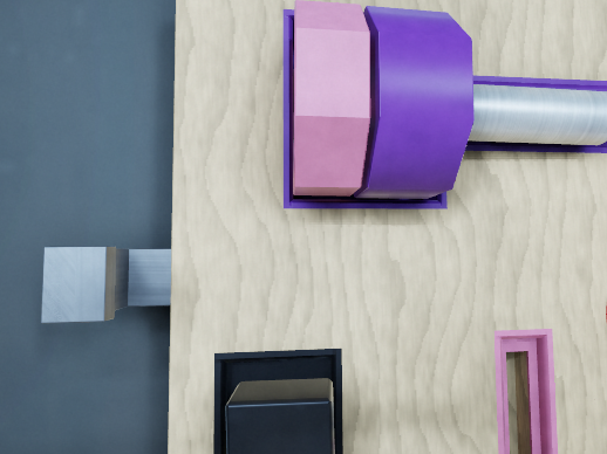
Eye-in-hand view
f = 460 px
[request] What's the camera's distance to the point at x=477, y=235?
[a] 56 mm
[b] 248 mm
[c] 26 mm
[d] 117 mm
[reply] [d]
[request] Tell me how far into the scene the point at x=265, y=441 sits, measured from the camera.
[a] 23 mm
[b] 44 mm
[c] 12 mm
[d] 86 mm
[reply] [d]
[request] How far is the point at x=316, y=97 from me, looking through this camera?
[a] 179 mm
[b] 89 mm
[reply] [b]
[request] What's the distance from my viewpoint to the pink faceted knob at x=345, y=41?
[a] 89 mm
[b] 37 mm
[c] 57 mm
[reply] [a]
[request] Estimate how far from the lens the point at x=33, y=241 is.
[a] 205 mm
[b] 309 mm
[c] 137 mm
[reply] [c]
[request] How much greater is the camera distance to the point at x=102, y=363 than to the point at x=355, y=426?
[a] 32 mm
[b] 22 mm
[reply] [b]
